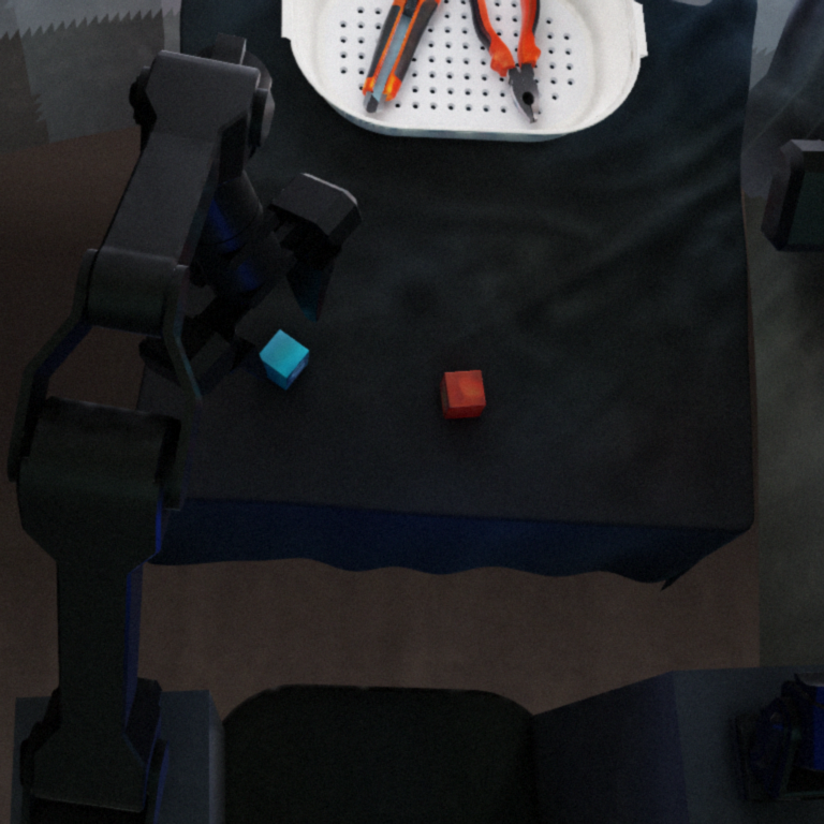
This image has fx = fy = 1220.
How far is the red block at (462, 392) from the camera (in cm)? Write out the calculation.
True size ≈ 3.9 cm
Opposite edges: (461, 371), (464, 417)
Apparent size = √((464 − 461)² + (417 − 371)²) = 46 px
Distance = focal length × true size ÷ apparent size = 1220 × 3.9 ÷ 46 = 103.4 cm
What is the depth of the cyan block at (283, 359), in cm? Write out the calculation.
True size ≈ 3.6 cm
Opposite edges: (266, 345), (299, 373)
Apparent size = √((299 − 266)² + (373 − 345)²) = 43 px
Distance = focal length × true size ÷ apparent size = 1220 × 3.6 ÷ 43 = 102.1 cm
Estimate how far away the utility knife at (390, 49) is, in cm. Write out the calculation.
True size ≈ 3.5 cm
Opposite edges: (376, 42), (411, 59)
Apparent size = √((411 − 376)² + (59 − 42)²) = 39 px
Distance = focal length × true size ÷ apparent size = 1220 × 3.5 ÷ 39 = 109.5 cm
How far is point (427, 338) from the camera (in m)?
1.018
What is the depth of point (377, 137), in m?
1.070
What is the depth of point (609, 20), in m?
1.108
